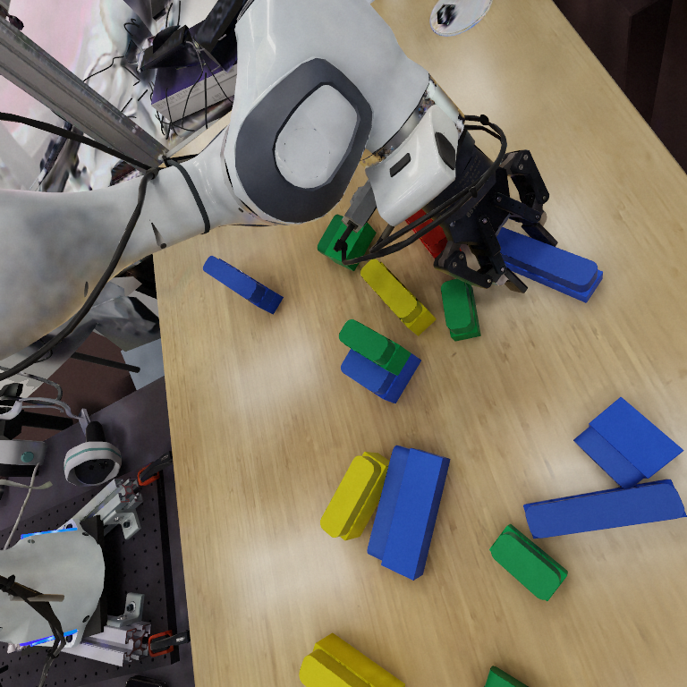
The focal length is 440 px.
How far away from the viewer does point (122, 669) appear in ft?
2.241

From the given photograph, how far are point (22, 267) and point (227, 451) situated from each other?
43.5 centimetres

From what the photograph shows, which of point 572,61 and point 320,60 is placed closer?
point 320,60

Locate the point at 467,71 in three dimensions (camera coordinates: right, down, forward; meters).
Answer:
(0.174, -0.383, 0.623)

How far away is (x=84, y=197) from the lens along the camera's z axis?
0.349 meters

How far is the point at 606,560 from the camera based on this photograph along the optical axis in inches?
16.14

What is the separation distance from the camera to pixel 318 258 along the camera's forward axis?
2.178 feet

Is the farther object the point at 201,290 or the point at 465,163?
the point at 201,290

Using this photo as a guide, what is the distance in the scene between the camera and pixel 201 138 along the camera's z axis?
0.882 m

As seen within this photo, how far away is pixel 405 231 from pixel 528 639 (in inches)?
15.73

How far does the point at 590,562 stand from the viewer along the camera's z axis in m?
0.415

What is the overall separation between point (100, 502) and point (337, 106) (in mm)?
735

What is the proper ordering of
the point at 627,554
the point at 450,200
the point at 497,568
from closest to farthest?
the point at 450,200, the point at 627,554, the point at 497,568

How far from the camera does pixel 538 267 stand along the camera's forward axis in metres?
0.467

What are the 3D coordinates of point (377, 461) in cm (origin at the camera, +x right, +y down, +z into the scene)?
(3.9, 13.3, 49.9)

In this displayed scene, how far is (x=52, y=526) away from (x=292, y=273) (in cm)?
68.7

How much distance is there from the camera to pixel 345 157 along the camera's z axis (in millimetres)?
313

